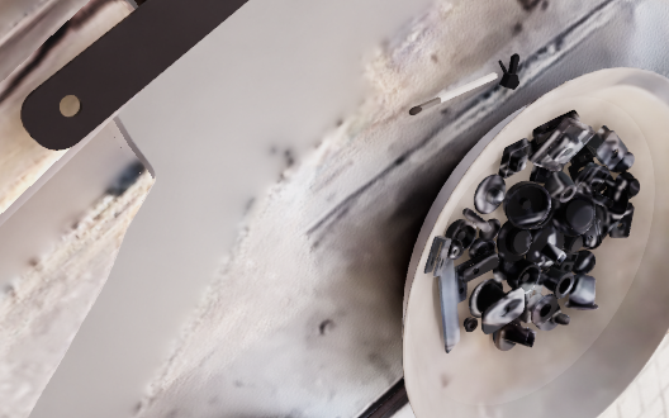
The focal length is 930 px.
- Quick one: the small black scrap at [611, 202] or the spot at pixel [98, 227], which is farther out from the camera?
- That's the small black scrap at [611, 202].
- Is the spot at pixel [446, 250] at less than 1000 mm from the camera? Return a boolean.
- True
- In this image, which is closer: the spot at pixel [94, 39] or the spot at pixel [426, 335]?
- The spot at pixel [94, 39] is in front.
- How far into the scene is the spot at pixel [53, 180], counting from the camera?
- 243 mm, roughly.
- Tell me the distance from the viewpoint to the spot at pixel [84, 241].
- Somewhere near 256 mm.
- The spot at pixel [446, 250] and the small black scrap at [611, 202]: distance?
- ~102 mm
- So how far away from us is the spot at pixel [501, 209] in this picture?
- 456 mm or so.
